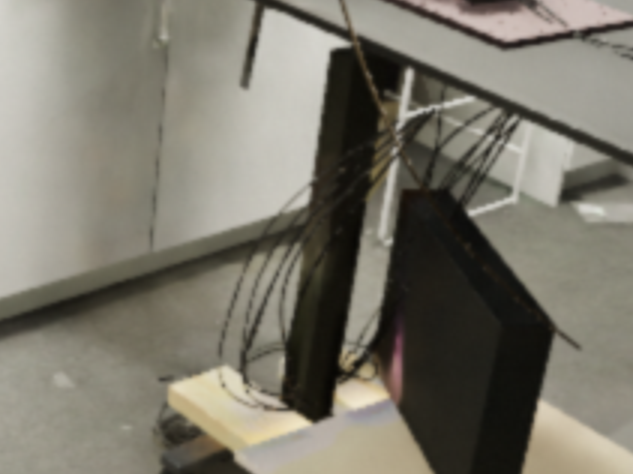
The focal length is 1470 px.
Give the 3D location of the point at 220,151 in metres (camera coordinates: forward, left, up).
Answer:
(3.125, 0.204, 0.182)

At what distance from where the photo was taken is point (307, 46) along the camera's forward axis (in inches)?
125.86

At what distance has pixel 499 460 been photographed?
226.5cm

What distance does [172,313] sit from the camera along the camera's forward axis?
309.5 centimetres

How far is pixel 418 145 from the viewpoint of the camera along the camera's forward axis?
4147 mm

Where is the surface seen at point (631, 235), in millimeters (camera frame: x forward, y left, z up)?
(3772, -809, 4)

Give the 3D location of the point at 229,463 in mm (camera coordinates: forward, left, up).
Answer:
(2628, 156, -406)

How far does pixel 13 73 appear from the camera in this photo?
2.648 metres

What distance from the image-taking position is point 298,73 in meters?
3.210

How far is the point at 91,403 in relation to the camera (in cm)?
274.6

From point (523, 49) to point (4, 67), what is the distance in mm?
1066

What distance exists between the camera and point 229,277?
3.276 metres

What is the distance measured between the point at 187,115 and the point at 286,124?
12.13 inches

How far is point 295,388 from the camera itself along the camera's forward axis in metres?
2.564
